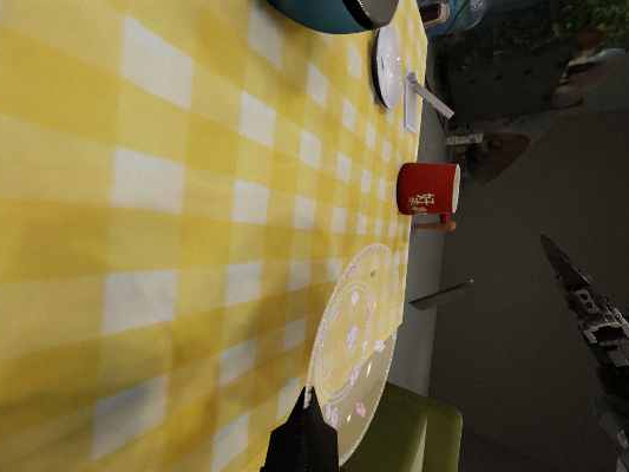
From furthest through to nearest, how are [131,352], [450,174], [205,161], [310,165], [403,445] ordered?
[403,445]
[450,174]
[310,165]
[205,161]
[131,352]

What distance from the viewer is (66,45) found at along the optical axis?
9.6cm

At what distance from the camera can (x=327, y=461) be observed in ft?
0.308

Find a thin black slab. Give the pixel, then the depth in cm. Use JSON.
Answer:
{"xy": [443, 295], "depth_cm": 37.6}

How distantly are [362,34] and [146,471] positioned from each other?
38.7cm

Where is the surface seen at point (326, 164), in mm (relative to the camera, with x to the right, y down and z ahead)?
(12, -67, 244)

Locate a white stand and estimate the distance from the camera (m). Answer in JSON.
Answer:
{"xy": [408, 94], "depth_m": 0.427}

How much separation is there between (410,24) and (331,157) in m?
0.340

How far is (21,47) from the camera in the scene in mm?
87

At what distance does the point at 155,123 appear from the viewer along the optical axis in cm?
12.1

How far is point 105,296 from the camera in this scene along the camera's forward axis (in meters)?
0.112

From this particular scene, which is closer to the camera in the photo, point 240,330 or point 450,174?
point 240,330

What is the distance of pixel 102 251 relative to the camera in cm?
10.9

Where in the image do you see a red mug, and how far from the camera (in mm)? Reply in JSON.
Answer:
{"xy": [432, 190], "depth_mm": 392}

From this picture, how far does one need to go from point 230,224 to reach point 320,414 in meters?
0.111

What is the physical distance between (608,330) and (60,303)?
1.511 ft

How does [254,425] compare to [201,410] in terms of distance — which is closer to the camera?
[201,410]

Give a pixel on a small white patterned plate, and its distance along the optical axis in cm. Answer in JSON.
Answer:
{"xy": [392, 71], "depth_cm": 35.1}

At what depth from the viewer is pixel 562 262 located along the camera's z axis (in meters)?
0.276

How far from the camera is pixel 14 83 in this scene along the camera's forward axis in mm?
87

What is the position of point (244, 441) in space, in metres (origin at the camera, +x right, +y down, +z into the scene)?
(-0.049, 0.147, 0.188)
